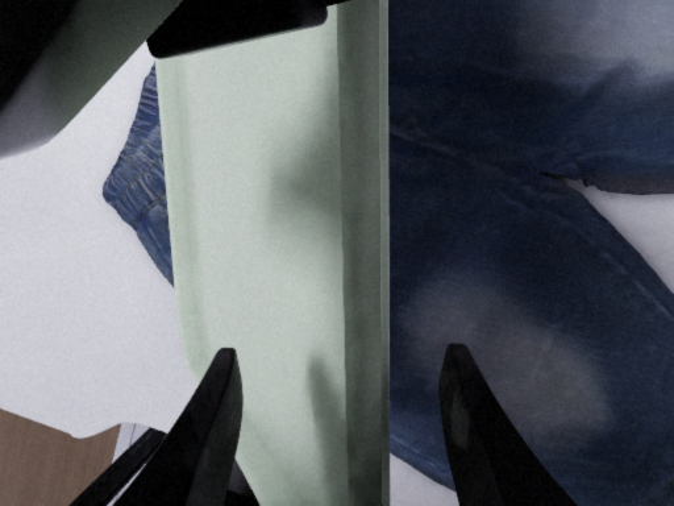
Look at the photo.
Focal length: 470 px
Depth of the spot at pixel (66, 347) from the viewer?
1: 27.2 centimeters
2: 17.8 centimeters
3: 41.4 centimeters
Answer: 3
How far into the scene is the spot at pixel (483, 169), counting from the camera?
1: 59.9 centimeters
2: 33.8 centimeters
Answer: 2
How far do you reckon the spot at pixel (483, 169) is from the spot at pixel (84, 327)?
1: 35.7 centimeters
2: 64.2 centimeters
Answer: 1
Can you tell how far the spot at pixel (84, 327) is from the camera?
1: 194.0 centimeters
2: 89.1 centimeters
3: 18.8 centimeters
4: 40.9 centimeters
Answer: 4
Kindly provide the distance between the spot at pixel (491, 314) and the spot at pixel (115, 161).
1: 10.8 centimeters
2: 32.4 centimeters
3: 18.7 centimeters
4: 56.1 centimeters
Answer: 2
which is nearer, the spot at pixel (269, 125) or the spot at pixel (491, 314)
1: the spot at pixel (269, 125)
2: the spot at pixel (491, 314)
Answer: 1
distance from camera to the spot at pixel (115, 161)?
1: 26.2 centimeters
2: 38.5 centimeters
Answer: 2
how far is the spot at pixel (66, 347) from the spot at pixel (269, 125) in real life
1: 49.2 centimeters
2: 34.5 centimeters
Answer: 2
